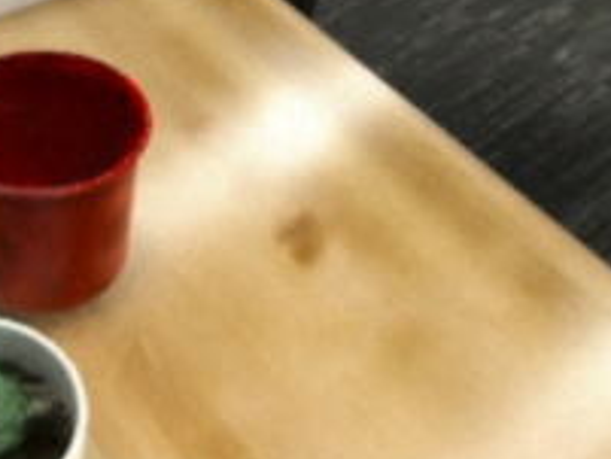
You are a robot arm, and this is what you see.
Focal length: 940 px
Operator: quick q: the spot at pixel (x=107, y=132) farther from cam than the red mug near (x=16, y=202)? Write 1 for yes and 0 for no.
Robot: 1
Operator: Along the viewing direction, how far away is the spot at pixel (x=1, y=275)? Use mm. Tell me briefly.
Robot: Close to 373 mm.
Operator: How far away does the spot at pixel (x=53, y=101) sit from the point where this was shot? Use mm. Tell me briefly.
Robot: Somewhere near 406 mm.
